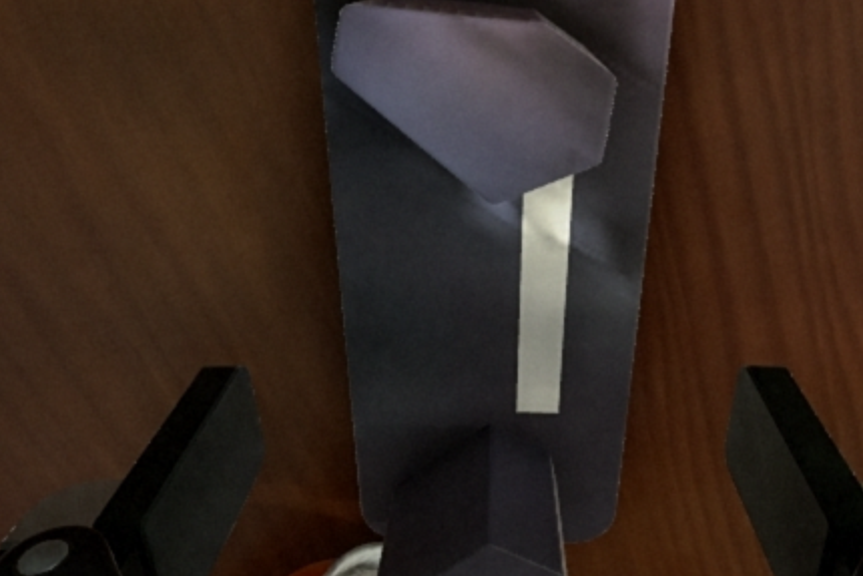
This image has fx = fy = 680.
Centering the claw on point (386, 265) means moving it 0.9 inches left and 0.7 inches up.
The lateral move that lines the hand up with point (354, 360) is 1.2 inches left.
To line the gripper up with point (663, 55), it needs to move 1.1 inches right.
